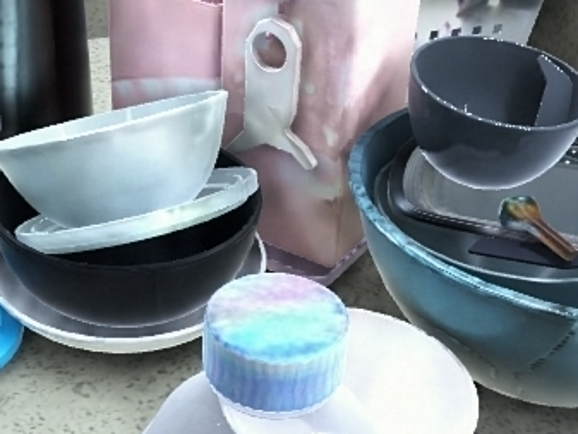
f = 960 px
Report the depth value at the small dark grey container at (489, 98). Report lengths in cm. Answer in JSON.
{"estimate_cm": 63.6}
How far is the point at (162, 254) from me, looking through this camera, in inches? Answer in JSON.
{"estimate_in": 25.2}
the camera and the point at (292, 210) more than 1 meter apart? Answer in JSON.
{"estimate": false}
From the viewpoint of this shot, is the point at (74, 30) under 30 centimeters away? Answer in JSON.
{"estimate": false}
